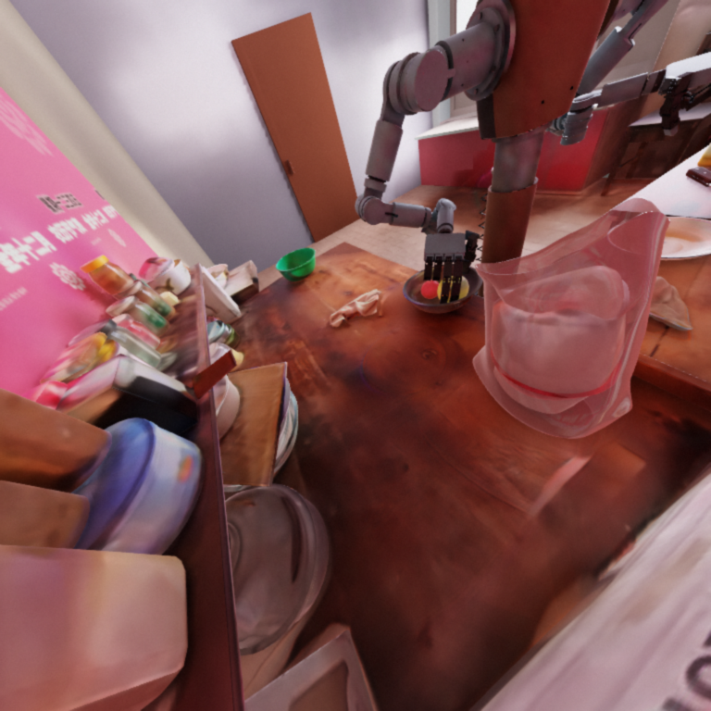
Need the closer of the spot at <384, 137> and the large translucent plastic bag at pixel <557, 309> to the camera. The large translucent plastic bag at pixel <557, 309>
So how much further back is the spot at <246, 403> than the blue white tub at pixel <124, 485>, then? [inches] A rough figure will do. Roughly 11 inches
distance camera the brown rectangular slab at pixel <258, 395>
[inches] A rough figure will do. Roughly 20 inches
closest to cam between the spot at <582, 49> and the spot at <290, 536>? The spot at <290, 536>
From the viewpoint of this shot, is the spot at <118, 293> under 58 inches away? Yes
